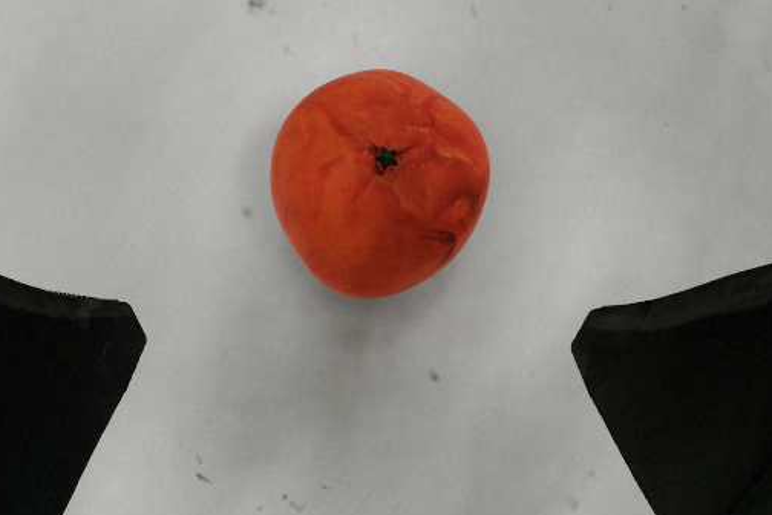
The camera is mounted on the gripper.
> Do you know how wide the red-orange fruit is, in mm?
60
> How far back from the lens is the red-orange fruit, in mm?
121
